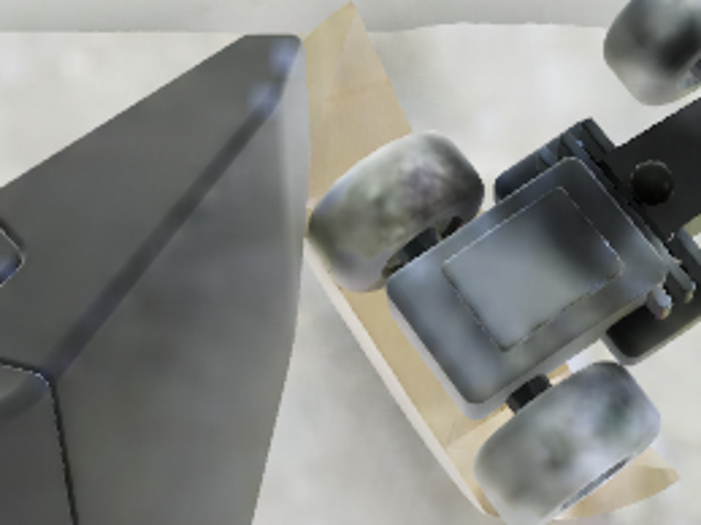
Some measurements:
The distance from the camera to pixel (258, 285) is 9cm.
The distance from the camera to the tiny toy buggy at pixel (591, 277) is 10cm.
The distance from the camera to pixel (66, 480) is 6cm.
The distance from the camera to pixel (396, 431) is 22cm.
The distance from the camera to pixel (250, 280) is 9cm.
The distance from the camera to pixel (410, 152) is 10cm.
